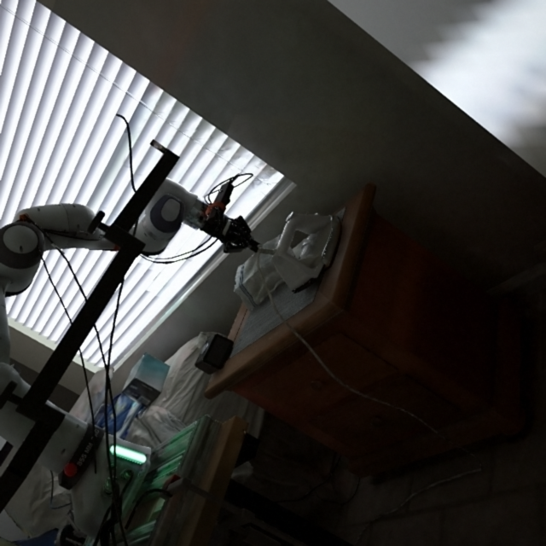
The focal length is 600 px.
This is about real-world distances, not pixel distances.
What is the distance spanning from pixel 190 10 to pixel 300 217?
1.825 feet

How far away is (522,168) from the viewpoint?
4.828 feet

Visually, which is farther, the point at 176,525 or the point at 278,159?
the point at 278,159

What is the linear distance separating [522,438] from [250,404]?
0.94 m

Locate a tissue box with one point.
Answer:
(152, 368)

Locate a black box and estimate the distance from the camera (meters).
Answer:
(217, 352), 1.734 meters

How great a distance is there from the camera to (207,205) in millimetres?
1637

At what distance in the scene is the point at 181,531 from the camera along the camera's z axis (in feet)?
3.32

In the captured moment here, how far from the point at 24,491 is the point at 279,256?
1.41 m

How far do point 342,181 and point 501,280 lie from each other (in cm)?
56.3

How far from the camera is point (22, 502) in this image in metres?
2.12

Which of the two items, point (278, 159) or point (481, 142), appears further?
point (278, 159)

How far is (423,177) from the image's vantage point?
1.58 m

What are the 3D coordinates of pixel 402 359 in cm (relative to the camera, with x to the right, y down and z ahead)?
(30.6, 20.5, 141.8)

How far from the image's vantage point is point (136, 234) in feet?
5.29

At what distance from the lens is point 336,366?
1.51 metres

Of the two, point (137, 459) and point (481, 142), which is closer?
point (137, 459)

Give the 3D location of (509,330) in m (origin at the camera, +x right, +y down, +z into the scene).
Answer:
(0.635, 0.155, 1.605)

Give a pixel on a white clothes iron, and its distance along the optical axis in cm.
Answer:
(315, 252), 143.7 cm

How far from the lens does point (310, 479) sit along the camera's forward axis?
2030 millimetres
